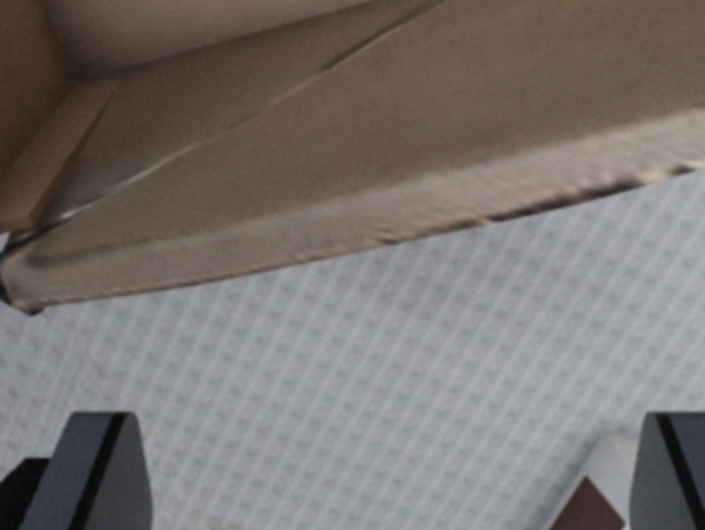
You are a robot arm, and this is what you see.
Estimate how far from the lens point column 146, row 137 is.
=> 0.222 m
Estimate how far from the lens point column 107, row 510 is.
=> 0.107 m
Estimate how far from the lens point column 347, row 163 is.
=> 0.185 m
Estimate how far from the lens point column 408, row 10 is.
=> 0.246 m
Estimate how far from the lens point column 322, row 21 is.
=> 0.258 m
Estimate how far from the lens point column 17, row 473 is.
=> 0.111 m
